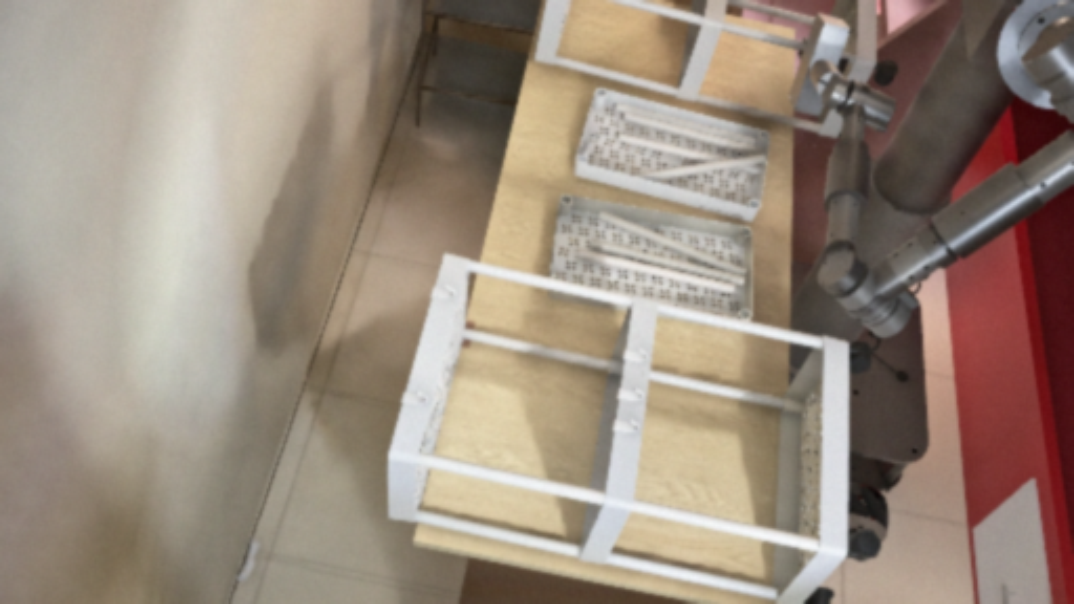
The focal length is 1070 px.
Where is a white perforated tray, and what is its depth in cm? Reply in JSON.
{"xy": [712, 229], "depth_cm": 183.6}
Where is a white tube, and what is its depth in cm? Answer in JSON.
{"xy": [699, 256], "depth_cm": 179.6}
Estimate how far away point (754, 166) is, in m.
1.929
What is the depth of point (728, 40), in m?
2.152
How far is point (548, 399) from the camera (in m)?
1.619
